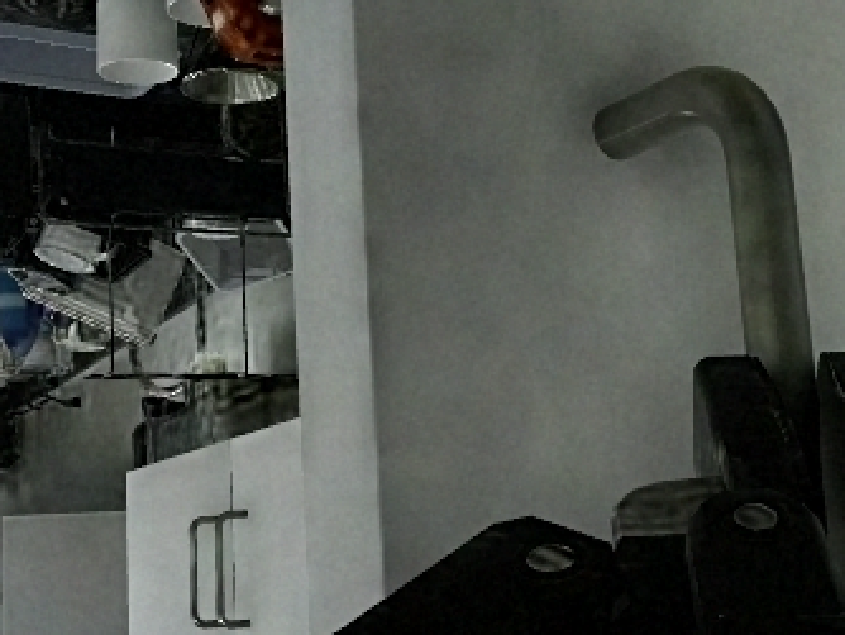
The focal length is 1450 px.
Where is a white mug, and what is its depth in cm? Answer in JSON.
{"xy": [140, 56], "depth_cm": 140.3}
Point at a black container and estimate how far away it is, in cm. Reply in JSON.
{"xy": [6, 122], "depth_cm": 169.1}
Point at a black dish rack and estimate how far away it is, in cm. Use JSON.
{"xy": [158, 165], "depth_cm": 177.3}
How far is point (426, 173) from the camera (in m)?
0.18
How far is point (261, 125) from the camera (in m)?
1.76
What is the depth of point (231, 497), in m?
1.42
